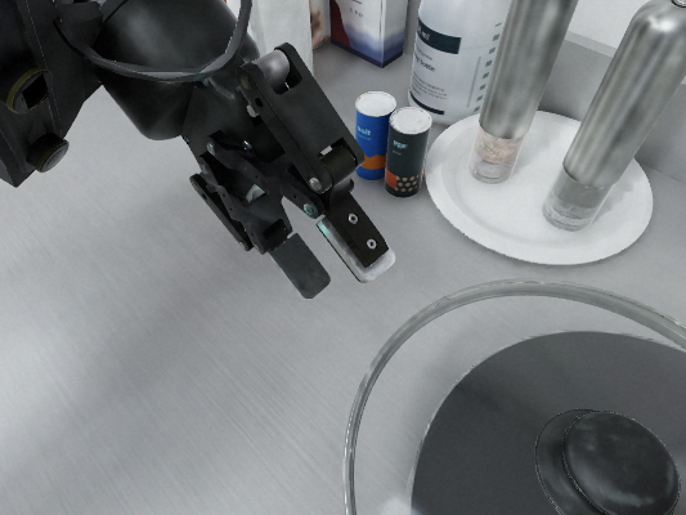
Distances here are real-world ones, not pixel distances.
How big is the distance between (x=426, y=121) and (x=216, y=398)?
319 mm

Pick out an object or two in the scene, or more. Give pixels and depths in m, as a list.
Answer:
- silver grinder [570,211]: 0.468 m
- dark small shaker [398,160]: 0.481 m

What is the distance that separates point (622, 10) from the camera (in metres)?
0.487

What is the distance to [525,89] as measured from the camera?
0.431 m

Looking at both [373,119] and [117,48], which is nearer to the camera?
[117,48]

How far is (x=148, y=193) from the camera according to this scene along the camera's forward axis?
1.744ft

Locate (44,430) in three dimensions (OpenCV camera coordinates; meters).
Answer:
(-0.245, 0.142, 0.376)

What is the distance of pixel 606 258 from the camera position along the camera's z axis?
0.473 meters

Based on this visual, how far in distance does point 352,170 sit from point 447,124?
43.3cm

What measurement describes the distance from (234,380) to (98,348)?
5.22 inches

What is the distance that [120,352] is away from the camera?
0.417m

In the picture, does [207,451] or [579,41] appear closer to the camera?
[207,451]

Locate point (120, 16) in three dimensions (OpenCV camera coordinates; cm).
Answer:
(-9.6, -10.4, 19.9)

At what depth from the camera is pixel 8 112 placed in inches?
7.25

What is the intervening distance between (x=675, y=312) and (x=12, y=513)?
568mm

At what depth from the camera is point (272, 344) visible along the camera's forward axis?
1.381ft

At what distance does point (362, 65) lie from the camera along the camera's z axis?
2.210 feet

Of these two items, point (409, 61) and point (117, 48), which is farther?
point (409, 61)
